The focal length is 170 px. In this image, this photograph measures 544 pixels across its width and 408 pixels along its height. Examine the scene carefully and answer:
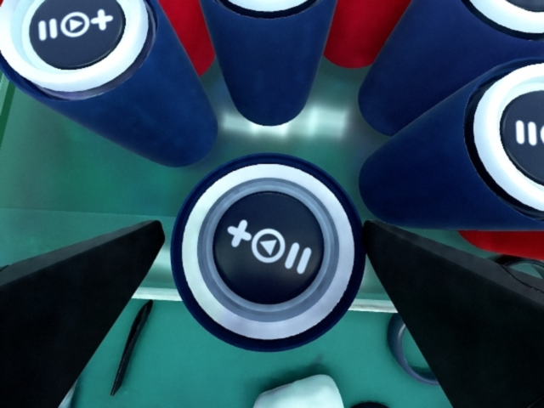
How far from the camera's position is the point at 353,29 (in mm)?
151

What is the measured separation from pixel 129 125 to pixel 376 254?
5.68 inches

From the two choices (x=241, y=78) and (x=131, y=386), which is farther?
(x=131, y=386)

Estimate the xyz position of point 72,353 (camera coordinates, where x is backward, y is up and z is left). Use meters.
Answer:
(-0.043, -0.037, 0.050)

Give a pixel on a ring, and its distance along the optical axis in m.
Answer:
(430,379), 0.169 m

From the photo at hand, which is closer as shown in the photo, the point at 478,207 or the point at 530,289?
the point at 530,289

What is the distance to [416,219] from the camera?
0.12 metres

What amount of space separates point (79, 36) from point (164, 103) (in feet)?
0.14

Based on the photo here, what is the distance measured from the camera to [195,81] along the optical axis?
0.12m

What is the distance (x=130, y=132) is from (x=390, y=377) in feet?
1.06

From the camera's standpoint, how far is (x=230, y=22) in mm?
90

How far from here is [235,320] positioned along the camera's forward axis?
0.07m

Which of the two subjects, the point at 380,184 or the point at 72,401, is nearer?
the point at 380,184

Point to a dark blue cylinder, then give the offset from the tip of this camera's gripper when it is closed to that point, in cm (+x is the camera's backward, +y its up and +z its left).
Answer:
(268, 223), offset (0.1, 0.3, -0.2)

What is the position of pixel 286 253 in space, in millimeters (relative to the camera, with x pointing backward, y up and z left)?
(-71, -21, -6)

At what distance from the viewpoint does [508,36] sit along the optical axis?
3.34 inches

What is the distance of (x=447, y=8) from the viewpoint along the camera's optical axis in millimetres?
92

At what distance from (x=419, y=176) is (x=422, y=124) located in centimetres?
3.2

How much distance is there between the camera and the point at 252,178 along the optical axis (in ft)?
0.24
